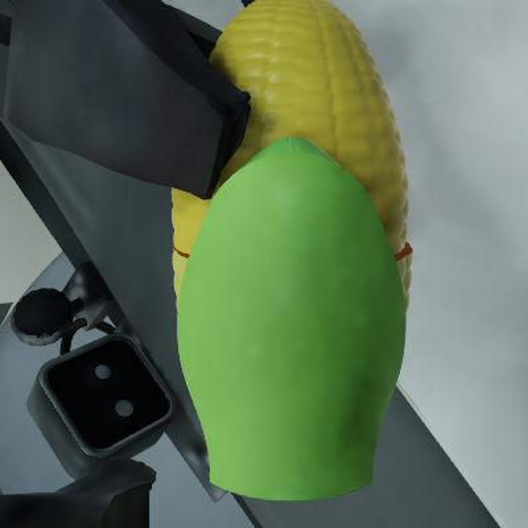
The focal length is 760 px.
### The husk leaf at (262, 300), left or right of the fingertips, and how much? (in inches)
Roughly 0.6 inches left for the husk leaf at (262, 300).

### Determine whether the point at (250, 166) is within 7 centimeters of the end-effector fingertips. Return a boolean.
True

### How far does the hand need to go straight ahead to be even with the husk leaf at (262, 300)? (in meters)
The husk leaf at (262, 300): 0.020 meters.

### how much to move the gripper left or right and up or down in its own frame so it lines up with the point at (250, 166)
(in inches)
The alignment correction needed for the point at (250, 166) in the gripper's frame is 0.6 inches left and 1.2 inches up.

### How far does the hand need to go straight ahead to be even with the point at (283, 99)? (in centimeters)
Approximately 3.4 centimeters.

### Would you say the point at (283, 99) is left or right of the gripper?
Should be left.

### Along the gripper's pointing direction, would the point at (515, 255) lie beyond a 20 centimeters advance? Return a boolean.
False

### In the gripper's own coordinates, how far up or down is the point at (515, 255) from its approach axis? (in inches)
The TCP, moving up or down in the gripper frame to center on the point at (515, 255), needs to go 1.1 inches down.

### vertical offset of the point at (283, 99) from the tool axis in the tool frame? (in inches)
The up/down move of the end effector in its own frame that lines it up with the point at (283, 99) is 1.4 inches up.

